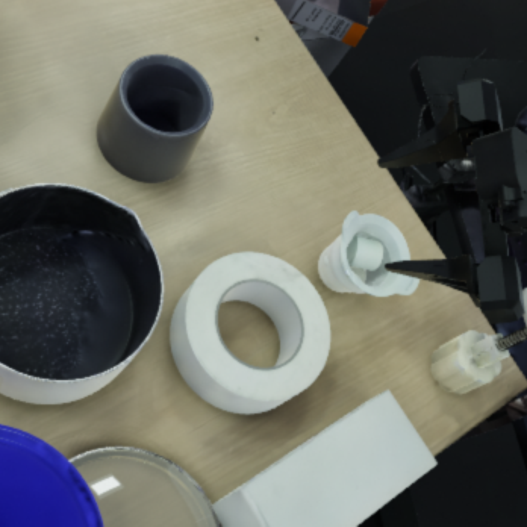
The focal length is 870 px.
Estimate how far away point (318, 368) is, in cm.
74.8
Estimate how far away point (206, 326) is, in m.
0.727
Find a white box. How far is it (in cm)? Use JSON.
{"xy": [336, 477], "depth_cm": 70.4}
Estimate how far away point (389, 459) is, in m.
0.727
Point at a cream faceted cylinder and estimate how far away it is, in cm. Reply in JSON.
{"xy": [468, 350], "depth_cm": 81.4}
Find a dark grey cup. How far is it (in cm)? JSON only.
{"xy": [171, 115], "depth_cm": 84.4}
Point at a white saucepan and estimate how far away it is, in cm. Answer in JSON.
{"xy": [84, 312], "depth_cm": 74.1}
